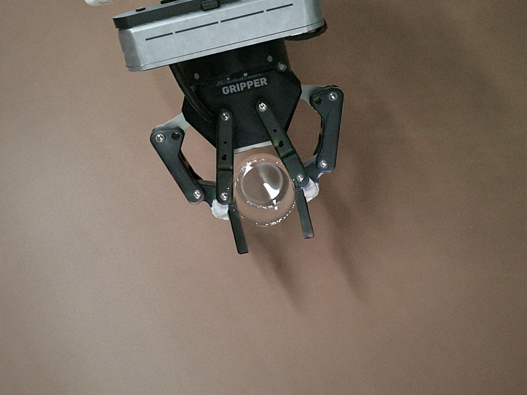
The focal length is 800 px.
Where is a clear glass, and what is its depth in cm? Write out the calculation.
Position in the image: (262, 176)
Edges: (234, 173), (293, 208)
Apparent size = √((293 − 234)² + (208 − 173)²) = 69 px
Actual size ≈ 4.8 cm
Distance = focal length × actual size / apparent size = 800 × 4.8 / 69 = 55.7 cm
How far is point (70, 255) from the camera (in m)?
0.688
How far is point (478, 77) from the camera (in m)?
0.713
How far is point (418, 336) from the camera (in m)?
0.645
